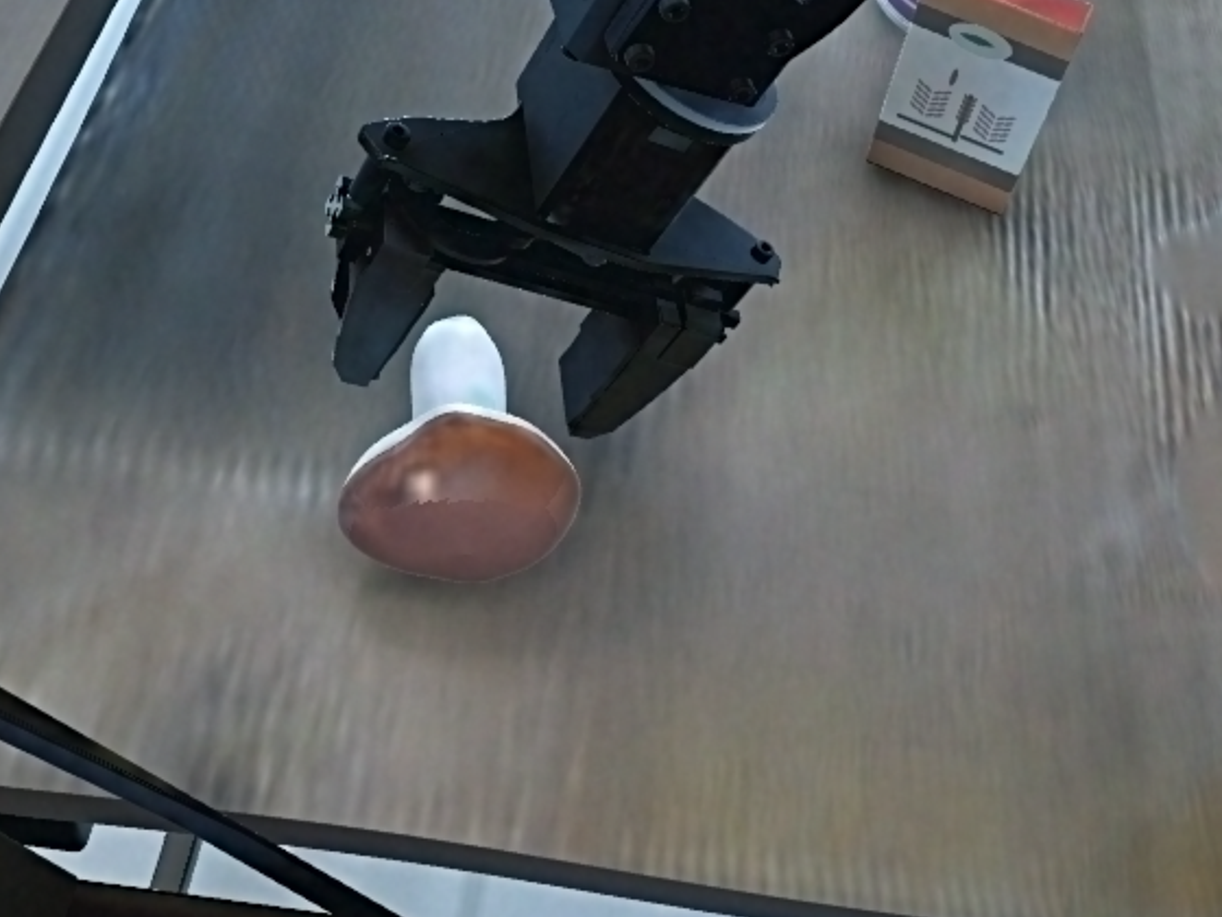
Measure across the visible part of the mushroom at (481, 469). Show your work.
Actual size ≈ 4.5 cm
Endpoints: (401, 428), (573, 517)
Apparent size = √((573 − 401)² + (517 − 428)²) = 194 px
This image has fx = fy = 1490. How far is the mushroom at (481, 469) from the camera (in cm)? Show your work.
Depth = focal length × actual size / apparent size = 1490 × 4.5 / 194 = 34.6 cm
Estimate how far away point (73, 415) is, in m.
0.38
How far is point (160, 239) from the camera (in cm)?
41.4
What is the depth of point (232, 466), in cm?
37.6
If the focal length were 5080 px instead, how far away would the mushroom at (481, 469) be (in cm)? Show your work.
Depth = focal length × actual size / apparent size = 5080 × 4.5 / 194 = 117.8 cm
